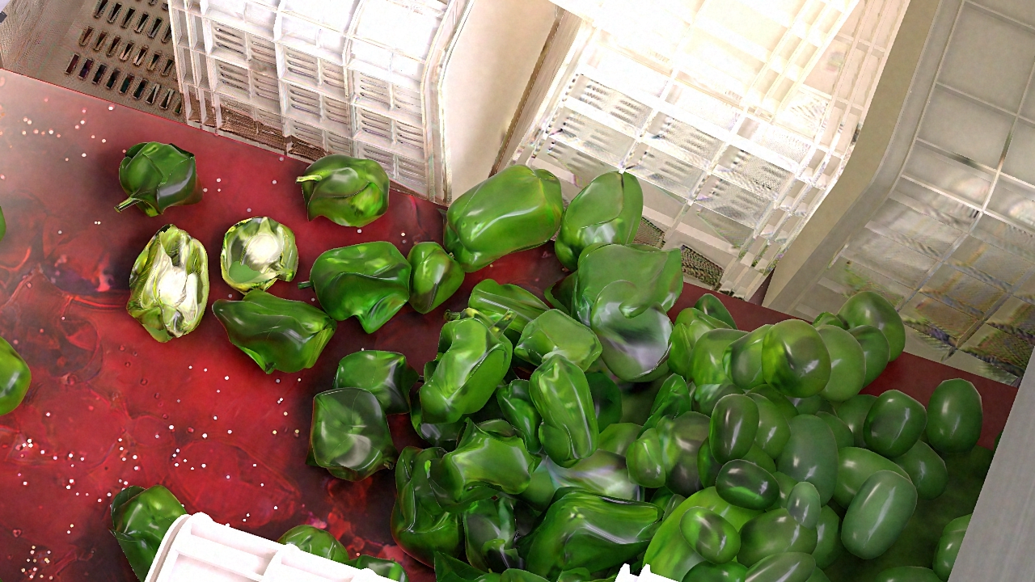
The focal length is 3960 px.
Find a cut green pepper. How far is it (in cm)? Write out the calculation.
Location: (175, 277)
Edge pixels: (143, 325), (202, 244)
Apparent span = sqrt((202 - 143)**2 + (325 - 244)**2) = 100 px
Physical span ~ 10.0 cm
Depth = focal length * physical span / apparent span = 3960 * 10.0 / 100 = 396.0 cm
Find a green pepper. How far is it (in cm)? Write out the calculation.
Location: (487, 219)
Edge pixels: (443, 238), (561, 191)
Apparent span = sqrt((561 - 443)**2 + (238 - 191)**2) = 127 px
Physical span ~ 12.7 cm
Depth = focal length * physical span / apparent span = 3960 * 12.7 / 127 = 396.0 cm
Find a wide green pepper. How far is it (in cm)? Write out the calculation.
Location: (356, 289)
Edge pixels: (330, 316), (392, 244)
Apparent span = sqrt((392 - 330)**2 + (316 - 244)**2) = 95 px
Physical span ~ 9.5 cm
Depth = focal length * physical span / apparent span = 3960 * 9.5 / 95 = 396.0 cm
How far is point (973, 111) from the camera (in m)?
3.811
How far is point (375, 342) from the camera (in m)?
3.907
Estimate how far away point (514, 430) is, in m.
3.730
